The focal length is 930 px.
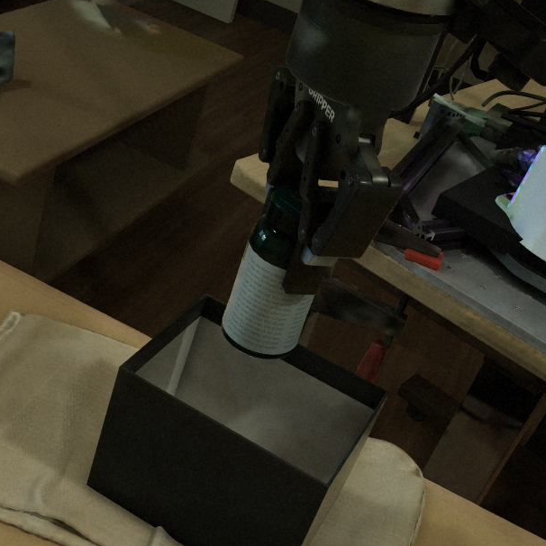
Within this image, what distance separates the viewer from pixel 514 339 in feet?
2.987

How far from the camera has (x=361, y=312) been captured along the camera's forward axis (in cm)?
99.9

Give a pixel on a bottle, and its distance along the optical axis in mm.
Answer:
(248,316), 575 mm

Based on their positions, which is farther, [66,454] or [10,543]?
[66,454]

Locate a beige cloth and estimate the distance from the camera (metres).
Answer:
(24, 400), 0.681 metres

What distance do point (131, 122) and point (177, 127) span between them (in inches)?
20.04

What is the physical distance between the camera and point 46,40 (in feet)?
7.238

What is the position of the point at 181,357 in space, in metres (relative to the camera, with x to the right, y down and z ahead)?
(-0.069, 0.063, 0.692)

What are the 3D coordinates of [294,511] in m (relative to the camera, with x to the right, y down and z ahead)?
(0.013, 0.145, 0.562)

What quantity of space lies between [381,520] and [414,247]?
1.120 ft

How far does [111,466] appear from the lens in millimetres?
614

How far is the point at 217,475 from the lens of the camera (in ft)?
1.890

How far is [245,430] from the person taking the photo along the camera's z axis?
708 millimetres

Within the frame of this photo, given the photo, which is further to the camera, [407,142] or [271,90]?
[407,142]

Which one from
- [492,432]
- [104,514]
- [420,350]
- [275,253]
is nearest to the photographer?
[275,253]

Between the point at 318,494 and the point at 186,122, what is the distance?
6.668 feet

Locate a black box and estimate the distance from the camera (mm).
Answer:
(207, 450), 572 mm

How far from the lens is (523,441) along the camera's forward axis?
2.203m

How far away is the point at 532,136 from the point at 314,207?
0.791 m

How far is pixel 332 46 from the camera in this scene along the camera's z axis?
1.545 ft
